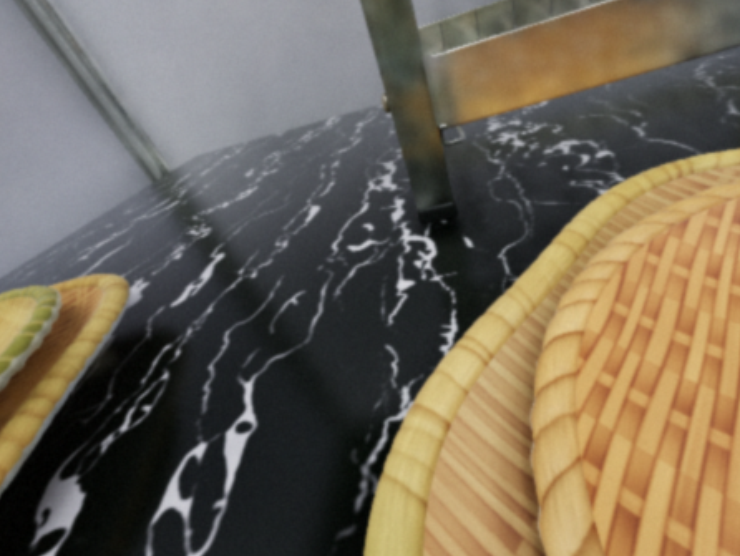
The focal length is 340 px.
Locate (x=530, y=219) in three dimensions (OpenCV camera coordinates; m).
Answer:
(0.082, -0.030, 0.162)

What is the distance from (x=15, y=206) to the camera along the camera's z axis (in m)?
0.487

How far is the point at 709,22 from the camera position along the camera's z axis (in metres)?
0.118

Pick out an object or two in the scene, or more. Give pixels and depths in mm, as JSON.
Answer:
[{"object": "metal dish rack", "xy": [495, 58], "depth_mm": 135}]

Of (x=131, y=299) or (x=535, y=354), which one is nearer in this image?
(x=535, y=354)

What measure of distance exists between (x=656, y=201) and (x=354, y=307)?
0.124 m

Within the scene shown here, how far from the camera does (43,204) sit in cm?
51.3

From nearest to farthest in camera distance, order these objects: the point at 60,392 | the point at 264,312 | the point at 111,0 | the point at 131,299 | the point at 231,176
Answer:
1. the point at 60,392
2. the point at 264,312
3. the point at 131,299
4. the point at 231,176
5. the point at 111,0

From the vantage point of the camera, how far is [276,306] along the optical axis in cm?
17.9

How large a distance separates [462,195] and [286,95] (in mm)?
452

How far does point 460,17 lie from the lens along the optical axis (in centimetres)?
34.5

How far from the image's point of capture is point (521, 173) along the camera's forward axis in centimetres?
20.3

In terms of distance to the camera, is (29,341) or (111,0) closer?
(29,341)

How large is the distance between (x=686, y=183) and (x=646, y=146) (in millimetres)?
94

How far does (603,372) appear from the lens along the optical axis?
0.066 metres

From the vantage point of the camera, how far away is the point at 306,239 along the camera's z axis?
0.228m

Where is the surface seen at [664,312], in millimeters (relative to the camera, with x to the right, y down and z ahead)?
(71, 8, 74)

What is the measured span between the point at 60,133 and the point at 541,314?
69.4cm
